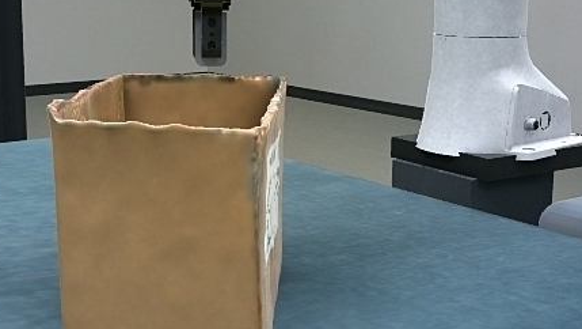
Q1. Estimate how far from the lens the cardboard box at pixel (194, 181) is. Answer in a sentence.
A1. From the viewpoint of this photo, the cardboard box at pixel (194, 181) is 60.3 cm away.

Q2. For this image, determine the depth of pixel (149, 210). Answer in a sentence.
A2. Relative to the camera, pixel (149, 210) sits at a depth of 61.1 cm.

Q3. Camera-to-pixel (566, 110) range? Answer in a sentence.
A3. The depth of pixel (566, 110) is 130.2 cm.

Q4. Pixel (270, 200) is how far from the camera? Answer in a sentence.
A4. Measured from the camera, pixel (270, 200) is 69.2 cm away.

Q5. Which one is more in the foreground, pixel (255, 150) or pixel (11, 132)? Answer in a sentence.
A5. The nearer to the camera, of pixel (255, 150) and pixel (11, 132), is pixel (255, 150).

